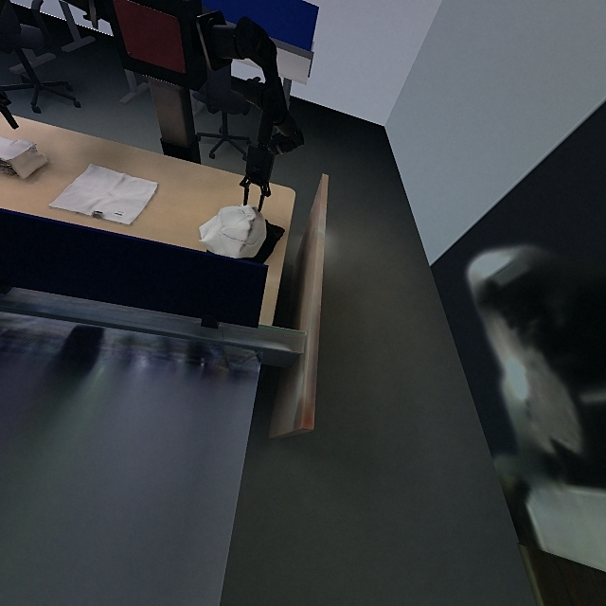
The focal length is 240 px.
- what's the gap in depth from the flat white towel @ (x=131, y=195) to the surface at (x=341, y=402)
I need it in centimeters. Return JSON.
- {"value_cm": 49.5}
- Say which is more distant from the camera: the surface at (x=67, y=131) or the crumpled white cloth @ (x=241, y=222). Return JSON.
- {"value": "surface at (x=67, y=131)"}
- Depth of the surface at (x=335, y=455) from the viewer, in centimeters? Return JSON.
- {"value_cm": 137.6}
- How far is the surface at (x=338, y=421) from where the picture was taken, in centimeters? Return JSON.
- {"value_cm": 147.6}
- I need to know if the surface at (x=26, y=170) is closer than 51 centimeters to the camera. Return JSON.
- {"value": false}
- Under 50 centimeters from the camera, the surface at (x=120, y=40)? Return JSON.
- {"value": false}
